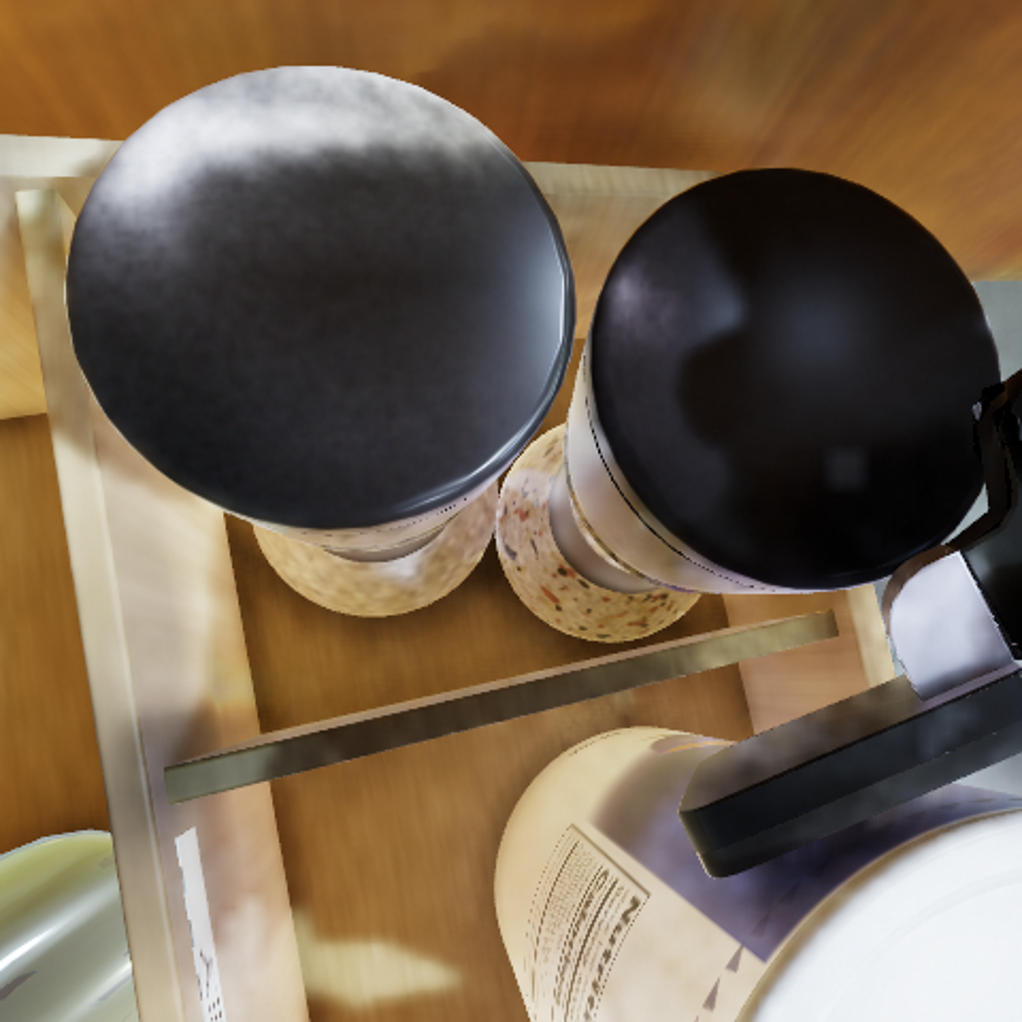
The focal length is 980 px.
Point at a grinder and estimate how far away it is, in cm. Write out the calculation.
Pixel: (375, 371)
Opposite edges: (132, 136), (510, 462)
Span in pixels = sqrt((510 - 132)**2 + (462 - 136)**2) = 499 px
True span ~ 5.8 cm
Distance = focal length * true span / span in pixels = 980 * 5.8 / 499 = 11.4 cm
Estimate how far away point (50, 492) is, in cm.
23.9
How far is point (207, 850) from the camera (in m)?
0.165
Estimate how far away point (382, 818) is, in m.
0.244
